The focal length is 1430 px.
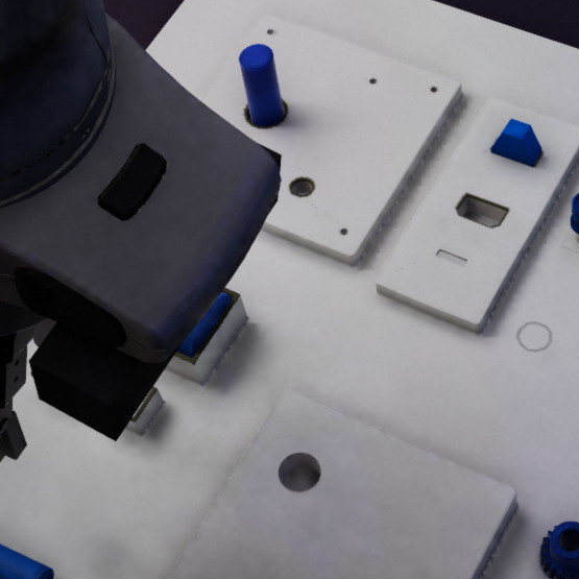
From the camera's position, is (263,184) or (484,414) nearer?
(263,184)

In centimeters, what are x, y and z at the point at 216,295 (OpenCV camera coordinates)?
(-1.9, 0.2, 37.2)

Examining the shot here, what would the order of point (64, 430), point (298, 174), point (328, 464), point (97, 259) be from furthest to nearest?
point (298, 174), point (64, 430), point (328, 464), point (97, 259)

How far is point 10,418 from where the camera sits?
0.511 metres

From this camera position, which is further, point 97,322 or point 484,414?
point 484,414

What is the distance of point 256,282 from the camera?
0.641 meters

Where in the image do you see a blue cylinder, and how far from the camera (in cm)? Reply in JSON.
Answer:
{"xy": [266, 89], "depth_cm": 65.7}

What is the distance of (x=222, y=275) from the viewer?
0.369 metres

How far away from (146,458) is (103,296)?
10.09 inches

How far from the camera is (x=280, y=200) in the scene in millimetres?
653

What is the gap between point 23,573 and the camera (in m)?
0.562

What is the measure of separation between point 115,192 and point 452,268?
0.287 meters

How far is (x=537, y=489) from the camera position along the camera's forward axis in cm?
57.1

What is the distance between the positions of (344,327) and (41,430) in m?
0.138

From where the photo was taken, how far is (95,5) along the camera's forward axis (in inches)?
13.91

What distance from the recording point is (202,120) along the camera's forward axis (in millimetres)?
377

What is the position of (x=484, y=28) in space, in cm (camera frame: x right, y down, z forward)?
(9.6, -12.9, 70.7)

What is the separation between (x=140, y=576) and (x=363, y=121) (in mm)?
239

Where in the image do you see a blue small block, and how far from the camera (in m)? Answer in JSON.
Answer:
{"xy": [528, 151], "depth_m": 0.641}
